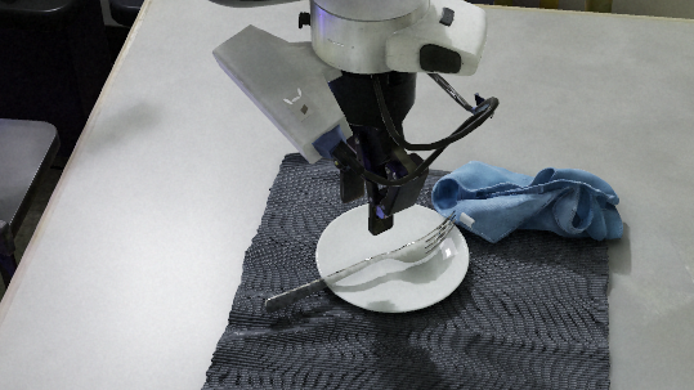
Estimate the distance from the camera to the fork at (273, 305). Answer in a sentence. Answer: It's roughly 36.1 inches from the lens.
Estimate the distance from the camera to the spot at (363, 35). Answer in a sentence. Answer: It's roughly 29.0 inches from the lens.
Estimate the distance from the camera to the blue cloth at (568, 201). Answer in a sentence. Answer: It's roughly 38.3 inches from the lens.
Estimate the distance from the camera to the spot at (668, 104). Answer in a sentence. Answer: It's roughly 45.7 inches from the lens.
